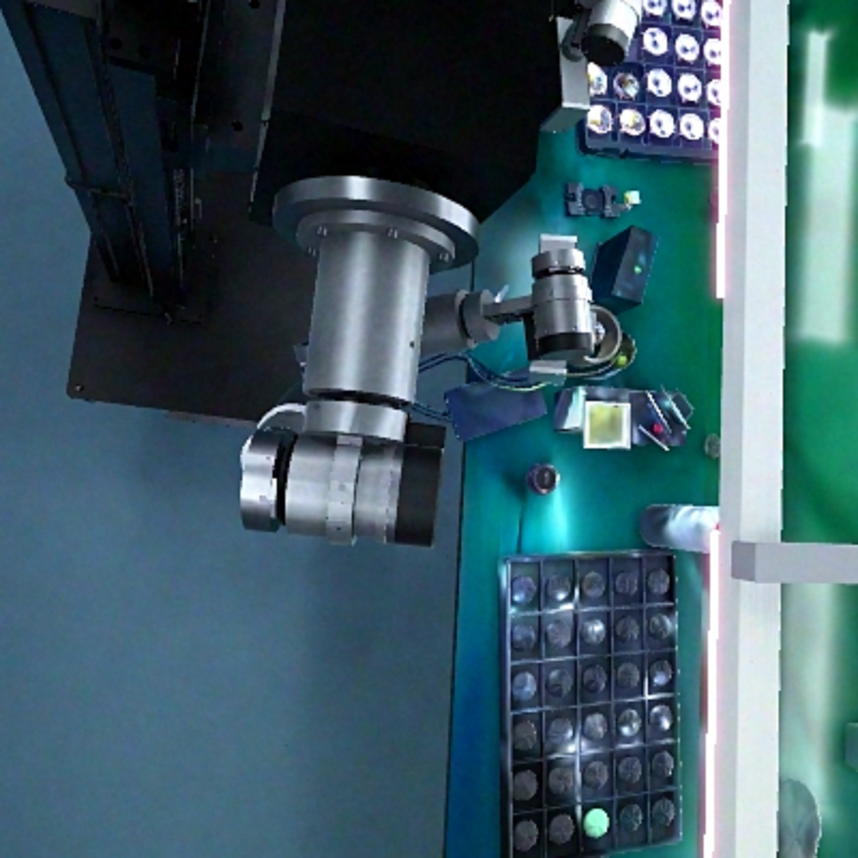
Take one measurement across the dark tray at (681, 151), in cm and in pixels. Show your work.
Physical size ~ 24.1 cm
Edge pixels: (647, 160), (650, 17)
Apparent size = sqrt((650 - 647)**2 + (160 - 17)**2) = 143 px
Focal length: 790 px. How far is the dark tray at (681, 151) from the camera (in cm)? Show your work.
Depth = focal length * physical size / apparent size = 790 * 24.1 / 143 = 133.1 cm
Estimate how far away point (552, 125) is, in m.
1.094
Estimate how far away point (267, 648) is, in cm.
176.5
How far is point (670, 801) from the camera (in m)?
1.221
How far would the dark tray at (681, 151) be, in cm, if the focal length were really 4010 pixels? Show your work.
Depth = focal length * physical size / apparent size = 4010 * 24.1 / 143 = 675.8 cm
